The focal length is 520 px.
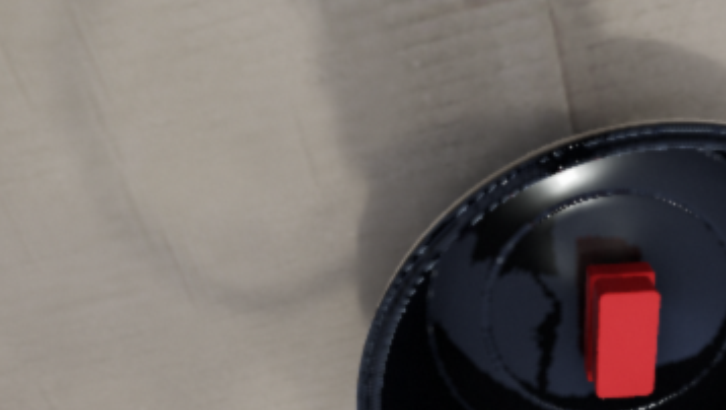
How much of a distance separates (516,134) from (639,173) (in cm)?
3.8

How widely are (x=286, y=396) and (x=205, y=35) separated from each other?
116mm

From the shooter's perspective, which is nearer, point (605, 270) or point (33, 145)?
point (605, 270)

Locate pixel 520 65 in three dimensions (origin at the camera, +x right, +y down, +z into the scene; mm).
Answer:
(44, -38, 134)

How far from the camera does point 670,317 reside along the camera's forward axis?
0.494 feet

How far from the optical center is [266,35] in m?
0.146

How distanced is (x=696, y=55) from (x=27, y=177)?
190 millimetres

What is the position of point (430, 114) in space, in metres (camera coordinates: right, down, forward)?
(0.021, -0.026, 0.145)

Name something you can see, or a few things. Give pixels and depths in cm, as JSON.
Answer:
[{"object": "red block", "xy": [621, 374], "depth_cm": 14.3}]

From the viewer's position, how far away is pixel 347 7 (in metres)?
0.138

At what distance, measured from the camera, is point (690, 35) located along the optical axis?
119 millimetres

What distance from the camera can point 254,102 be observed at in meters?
0.154

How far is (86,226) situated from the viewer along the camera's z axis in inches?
7.09

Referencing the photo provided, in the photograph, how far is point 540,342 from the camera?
6.43 inches

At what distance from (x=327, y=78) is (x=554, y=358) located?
11.2cm

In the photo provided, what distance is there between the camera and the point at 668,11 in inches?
4.66

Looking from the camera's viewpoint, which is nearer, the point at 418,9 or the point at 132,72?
the point at 418,9
